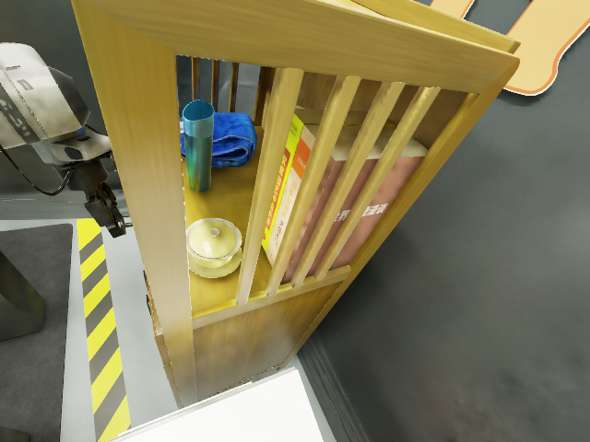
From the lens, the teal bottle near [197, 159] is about 55.9 centimeters away.
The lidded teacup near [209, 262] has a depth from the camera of 44.6 centimeters.
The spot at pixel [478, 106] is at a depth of 31.7 centimeters.
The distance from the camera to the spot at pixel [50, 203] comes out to 135.5 centimeters.
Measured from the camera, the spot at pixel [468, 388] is 67.9 centimeters away.
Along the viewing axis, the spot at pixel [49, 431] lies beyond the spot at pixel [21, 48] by 42.7 centimeters.
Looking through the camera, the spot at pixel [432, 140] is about 39.0 centimeters away.
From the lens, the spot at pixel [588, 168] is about 46.4 centimeters away.
